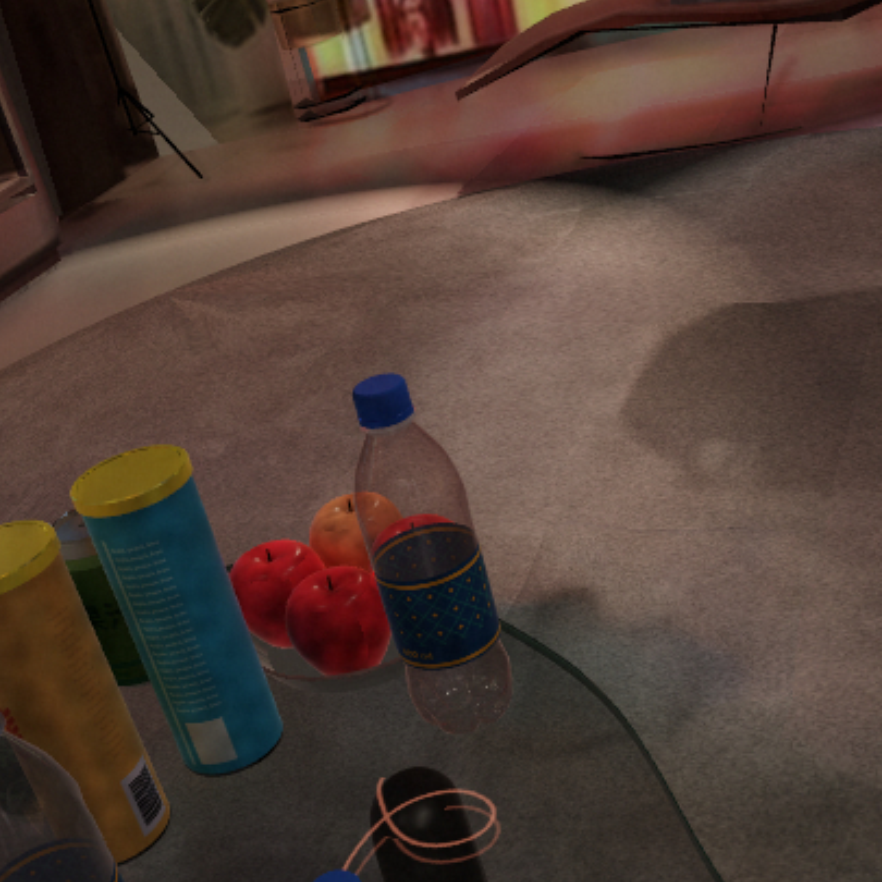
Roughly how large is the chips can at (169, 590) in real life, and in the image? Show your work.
True size ≈ 21.0 cm
Opposite edges: (121, 453), (234, 773)
Apparent size = sqrt((234 - 121)^2 + (773 - 453)^2) = 339 px
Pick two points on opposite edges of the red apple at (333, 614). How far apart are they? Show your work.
True size ≈ 7.0 cm
Opposite edges: (320, 570), (351, 672)
Apparent size = sqrt((351 - 320)^2 + (672 - 570)^2) = 107 px
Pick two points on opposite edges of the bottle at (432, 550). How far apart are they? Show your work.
True size ≈ 6.2 cm
Opposite edges: (372, 568), (477, 538)
Apparent size = sqrt((477 - 372)^2 + (568 - 538)^2) = 109 px
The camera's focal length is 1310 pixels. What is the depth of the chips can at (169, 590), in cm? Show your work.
Depth = focal length * true size / apparent size = 1310 * 21.0 / 339 = 81.2 cm
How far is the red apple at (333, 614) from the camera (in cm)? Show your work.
Depth = focal length * true size / apparent size = 1310 * 7.0 / 107 = 85.7 cm
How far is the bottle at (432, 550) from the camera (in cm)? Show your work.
Depth = focal length * true size / apparent size = 1310 * 6.2 / 109 = 74.5 cm
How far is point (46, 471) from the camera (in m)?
2.47
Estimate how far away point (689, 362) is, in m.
2.14
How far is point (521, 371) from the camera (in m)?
2.29
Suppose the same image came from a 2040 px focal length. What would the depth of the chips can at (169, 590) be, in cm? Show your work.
Depth = focal length * true size / apparent size = 2040 * 21.0 / 339 = 126.4 cm
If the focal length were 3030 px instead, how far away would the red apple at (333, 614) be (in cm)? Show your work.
Depth = focal length * true size / apparent size = 3030 * 7.0 / 107 = 198.2 cm
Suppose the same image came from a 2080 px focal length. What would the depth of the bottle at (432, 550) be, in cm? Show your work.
Depth = focal length * true size / apparent size = 2080 * 6.2 / 109 = 118.3 cm
